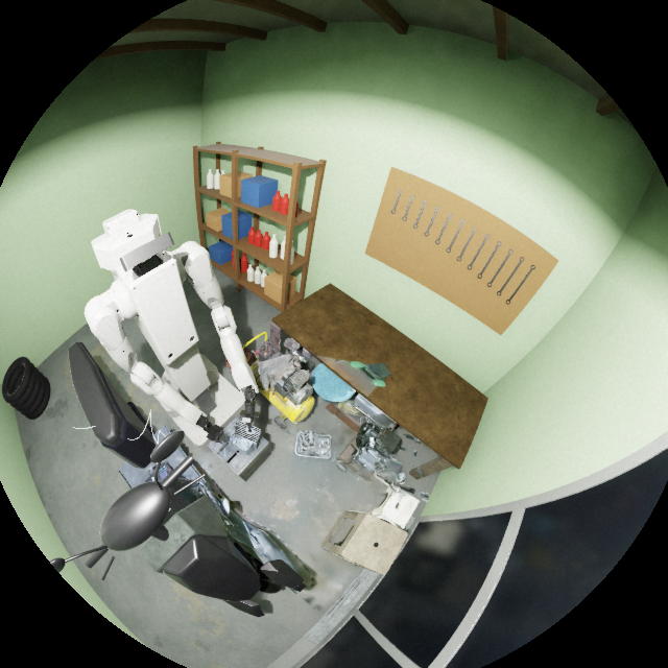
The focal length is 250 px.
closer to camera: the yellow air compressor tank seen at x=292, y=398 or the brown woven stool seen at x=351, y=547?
the brown woven stool
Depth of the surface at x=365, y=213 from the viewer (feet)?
approximately 5.4 feet
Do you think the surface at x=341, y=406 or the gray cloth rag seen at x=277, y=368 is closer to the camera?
the gray cloth rag seen at x=277, y=368
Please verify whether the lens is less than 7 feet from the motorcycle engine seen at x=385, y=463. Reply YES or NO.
YES
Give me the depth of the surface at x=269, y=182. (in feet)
approximately 5.7 feet
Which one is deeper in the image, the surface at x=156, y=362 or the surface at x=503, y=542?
the surface at x=156, y=362
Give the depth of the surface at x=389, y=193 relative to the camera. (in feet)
approximately 4.7 feet
